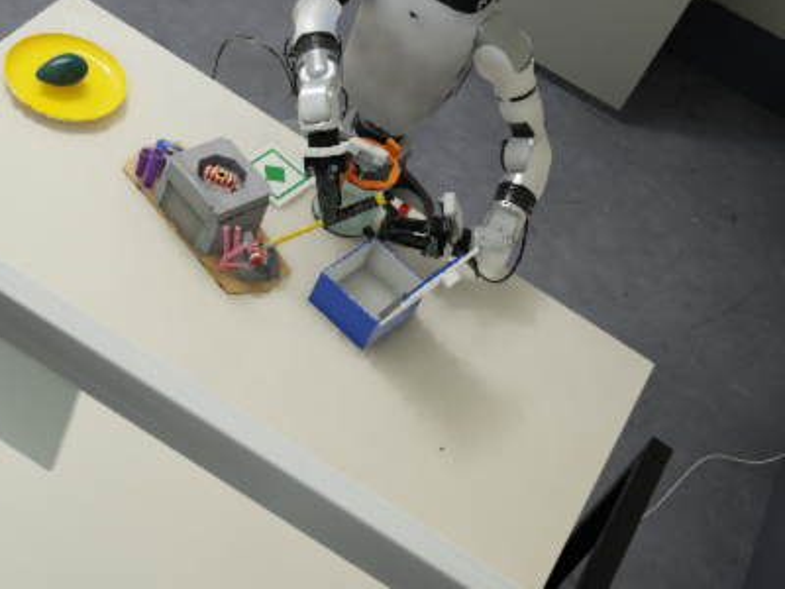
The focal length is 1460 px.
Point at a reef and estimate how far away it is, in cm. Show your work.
Pixel: (218, 244)
Edge pixels: (182, 239), (260, 173)
Span in the image = √((260 - 182)² + (239 - 173)²) = 102 px
Physical span ≈ 15.8 cm
Depth = focal length × physical span / span in the image = 1460 × 15.8 / 102 = 226.2 cm
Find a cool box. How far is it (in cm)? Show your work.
Pixel: (379, 305)
Edge pixels: (369, 240), (416, 306)
Span in the image = √((416 - 369)² + (306 - 240)²) = 81 px
Physical span ≈ 12.6 cm
Depth = focal length × physical span / span in the image = 1460 × 12.6 / 81 = 227.1 cm
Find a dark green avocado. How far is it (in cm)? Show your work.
Pixel: (57, 65)
Edge pixels: (35, 70), (88, 70)
Span in the image = 88 - 35 = 53 px
Physical span ≈ 8.5 cm
Depth = focal length × physical span / span in the image = 1460 × 8.5 / 53 = 234.2 cm
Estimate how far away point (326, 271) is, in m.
2.202
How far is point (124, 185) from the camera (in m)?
2.291
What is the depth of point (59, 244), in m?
2.172
